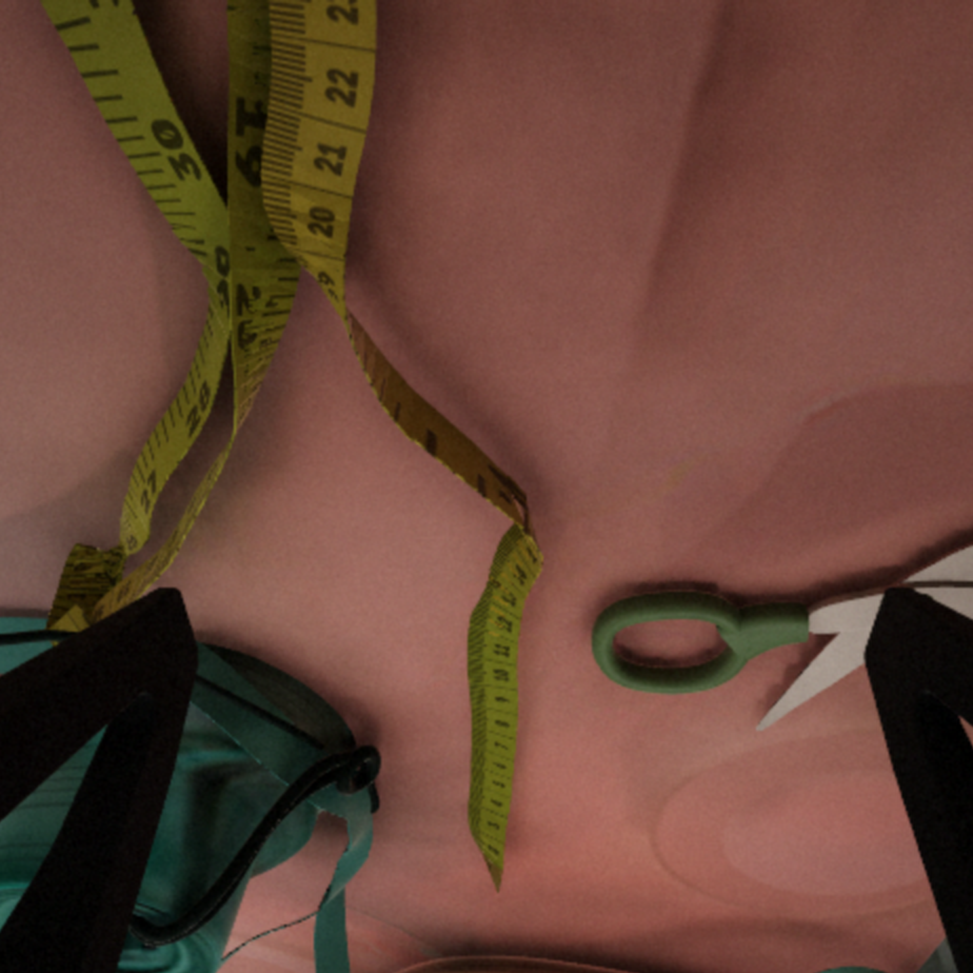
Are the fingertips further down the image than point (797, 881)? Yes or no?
no
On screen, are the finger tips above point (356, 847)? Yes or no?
yes
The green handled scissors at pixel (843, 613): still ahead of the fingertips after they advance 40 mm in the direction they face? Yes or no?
yes
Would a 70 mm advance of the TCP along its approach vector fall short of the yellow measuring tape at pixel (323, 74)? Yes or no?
no
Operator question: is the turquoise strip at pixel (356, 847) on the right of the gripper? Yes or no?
no
